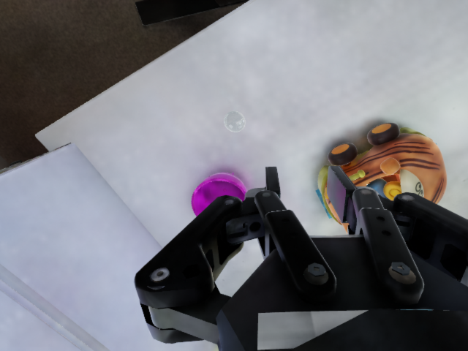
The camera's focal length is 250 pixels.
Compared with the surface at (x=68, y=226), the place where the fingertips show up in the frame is higher.
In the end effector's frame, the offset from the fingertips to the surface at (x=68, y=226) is 0.196 m to the left, 0.057 m down and 0.032 m forward.
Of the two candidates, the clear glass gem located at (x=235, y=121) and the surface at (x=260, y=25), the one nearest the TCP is the clear glass gem located at (x=235, y=121).
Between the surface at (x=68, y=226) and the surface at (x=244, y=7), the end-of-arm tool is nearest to the surface at (x=244, y=7).
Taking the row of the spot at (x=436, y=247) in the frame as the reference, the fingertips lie above it.
